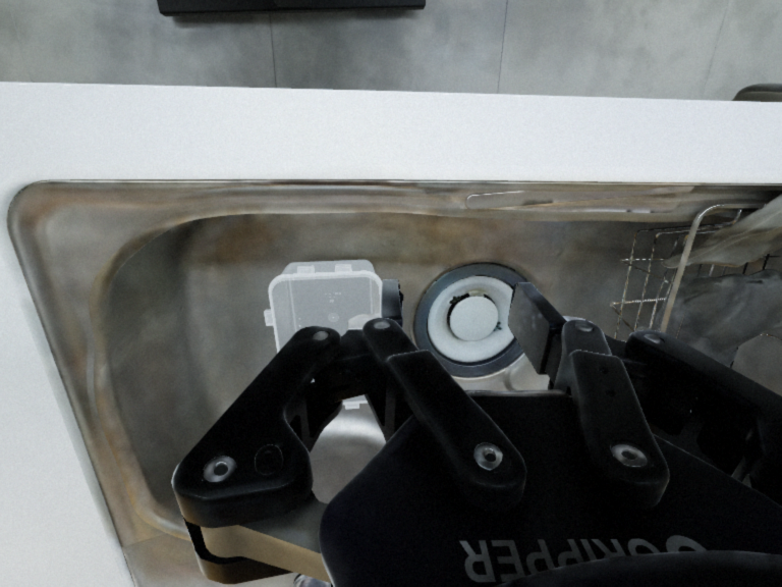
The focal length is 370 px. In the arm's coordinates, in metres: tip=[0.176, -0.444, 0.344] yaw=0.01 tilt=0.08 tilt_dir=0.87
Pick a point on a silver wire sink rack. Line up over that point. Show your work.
Silver wire sink rack: at (692, 228)
Where the gripper would land: (395, 202)
Gap right in the image ≈ 0.234 m
Gap up in the image ≈ 0.004 m
Image right, in the arm's axes = (cos(yaw), sin(yaw)) = (cos(0.01), sin(0.01)) = (1.000, 0.010)
Image up, in the arm's axes = (-sin(yaw), cos(yaw)) = (-0.010, 1.000)
Move = gap right × image right + gap up × image up = 0.234 × (1.000, 0.010) + 0.004 × (-0.010, 1.000) = (0.234, 0.006) m
Target = tip + move = (0.176, -0.444) + (0.234, 0.006) = (0.410, -0.438) m
Length of the move = √(0.234² + 0.006²) = 0.234 m
Lined up already (within 0.02 m)? 0.234 ≥ 0.02, so no
